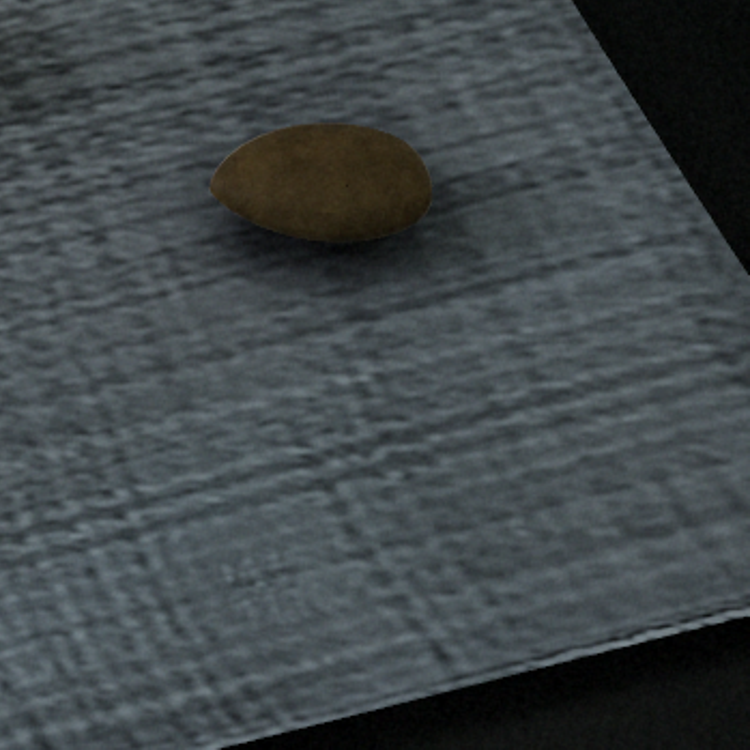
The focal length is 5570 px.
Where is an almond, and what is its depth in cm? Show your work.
Pixel: (278, 192)
Opposite edges: (211, 182), (431, 182)
Size in the image = 431 - 211 = 220 px
True size: about 1.9 cm
Distance = focal length * true size / size in the image = 5570 * 1.9 / 220 = 48.1 cm
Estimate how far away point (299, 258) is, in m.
0.48
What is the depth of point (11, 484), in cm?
45.4
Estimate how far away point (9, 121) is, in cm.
49.3
